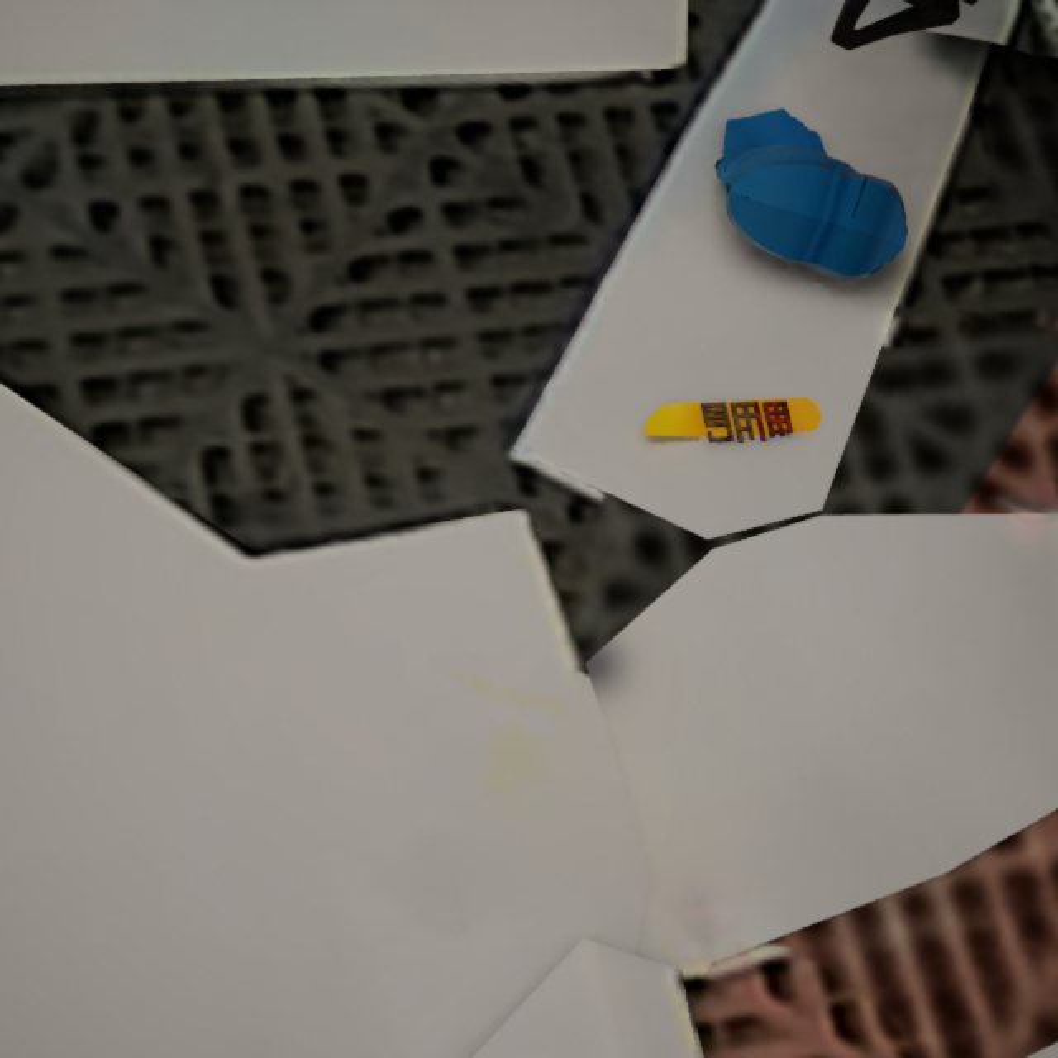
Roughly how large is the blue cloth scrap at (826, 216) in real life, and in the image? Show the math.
Actual span ≈ 13.1 cm
Edge pixels: (724, 146), (890, 260)
Apparent span = sqrt((890 - 724)^2 + (260 - 146)^2) = 201 px
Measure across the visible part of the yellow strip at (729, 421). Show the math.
Actual span ≈ 11.1 cm
Edge pixels: (646, 426), (821, 417)
Apparent span = sqrt((821 - 646)^2 + (426 - 417)^2) = 175 px
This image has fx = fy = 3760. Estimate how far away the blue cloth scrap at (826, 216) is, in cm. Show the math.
Distance from the camera = focal length * actual span / apparent span = 3760 * 13.1 / 201 = 245.1 cm
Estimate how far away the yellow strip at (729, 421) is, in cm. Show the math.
Distance from the camera = focal length * actual span / apparent span = 3760 * 11.1 / 175 = 238.5 cm
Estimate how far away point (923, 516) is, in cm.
227.8
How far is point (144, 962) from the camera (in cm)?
204.1
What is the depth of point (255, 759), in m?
2.114
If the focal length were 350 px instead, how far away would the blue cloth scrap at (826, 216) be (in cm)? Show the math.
Distance from the camera = focal length * actual span / apparent span = 350 * 13.1 / 201 = 22.8 cm
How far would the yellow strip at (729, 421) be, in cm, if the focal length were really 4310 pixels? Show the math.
Distance from the camera = focal length * actual span / apparent span = 4310 * 11.1 / 175 = 273.4 cm
